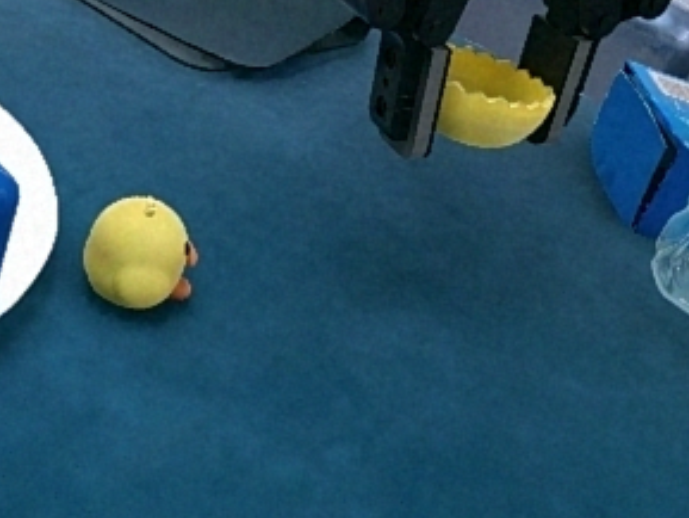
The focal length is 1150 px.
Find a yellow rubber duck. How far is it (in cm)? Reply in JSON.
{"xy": [153, 247], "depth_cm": 33.5}
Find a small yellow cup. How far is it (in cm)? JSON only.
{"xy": [480, 120], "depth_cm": 34.3}
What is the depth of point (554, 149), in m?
0.576
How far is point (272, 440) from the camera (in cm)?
31.7
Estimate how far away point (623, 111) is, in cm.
56.3
